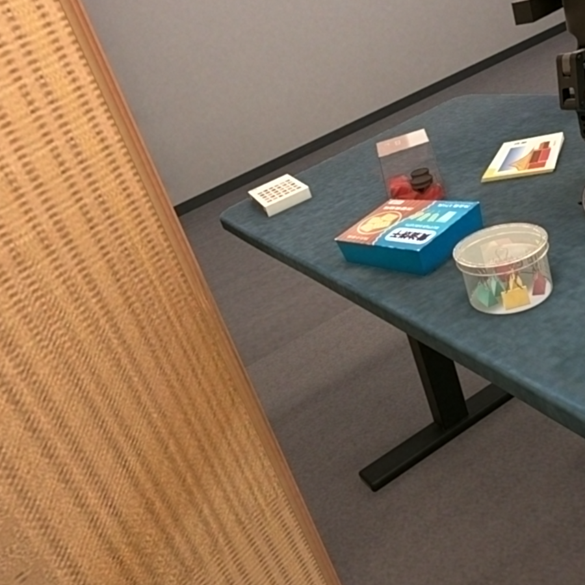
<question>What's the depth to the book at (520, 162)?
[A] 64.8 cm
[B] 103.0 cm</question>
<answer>[B]</answer>
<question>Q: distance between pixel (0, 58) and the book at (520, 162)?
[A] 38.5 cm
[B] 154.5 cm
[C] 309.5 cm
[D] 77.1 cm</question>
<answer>[D]</answer>
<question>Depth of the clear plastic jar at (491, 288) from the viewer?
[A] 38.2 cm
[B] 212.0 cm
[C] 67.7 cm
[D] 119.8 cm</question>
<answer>[C]</answer>
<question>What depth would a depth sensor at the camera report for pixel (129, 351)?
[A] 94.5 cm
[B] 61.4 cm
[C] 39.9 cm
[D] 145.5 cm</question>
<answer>[A]</answer>
